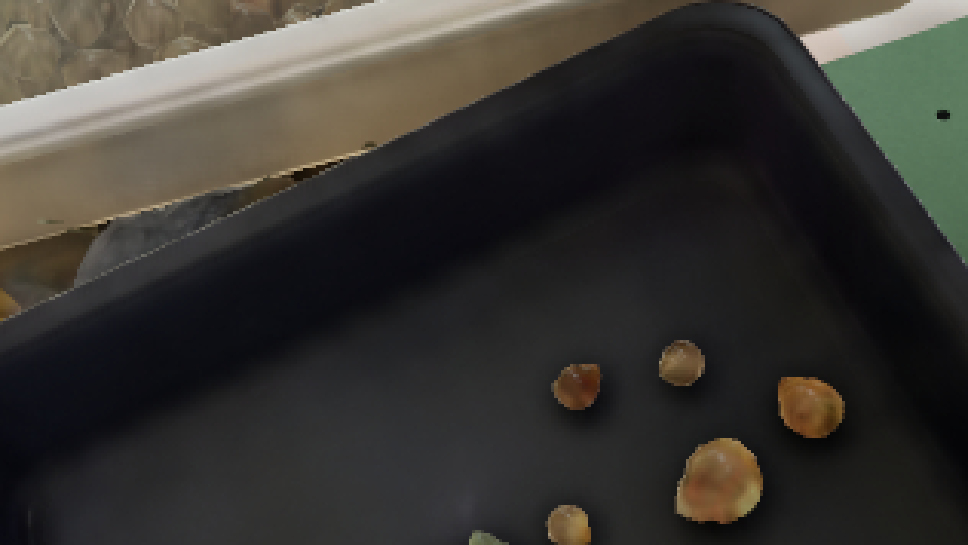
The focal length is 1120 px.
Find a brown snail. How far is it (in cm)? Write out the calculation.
Pixel: (715, 466)
Opposite edges: (719, 437), (719, 522)
Apparent size = 522 − 437 = 85 px
Actual size ≈ 2.5 cm
Distance = focal length × actual size ÷ apparent size = 1120 × 2.5 ÷ 85 = 32.9 cm
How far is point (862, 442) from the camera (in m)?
0.36
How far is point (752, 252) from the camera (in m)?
0.40
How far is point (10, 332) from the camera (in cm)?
37.8
